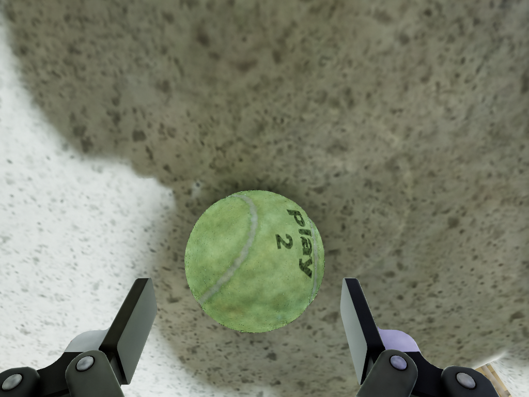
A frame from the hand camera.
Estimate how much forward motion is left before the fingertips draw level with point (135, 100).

Close to 3.7 centimetres.

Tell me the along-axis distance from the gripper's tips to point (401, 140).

Around 3.5 centimetres to go.

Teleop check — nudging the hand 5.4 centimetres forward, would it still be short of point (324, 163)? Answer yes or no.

no

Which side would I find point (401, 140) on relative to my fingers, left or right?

Right, as far as I can tell.

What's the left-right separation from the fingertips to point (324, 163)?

3.9 centimetres right, more or less.

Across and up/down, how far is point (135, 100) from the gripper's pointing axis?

Move 5.7 centimetres left and 8.0 centimetres up.

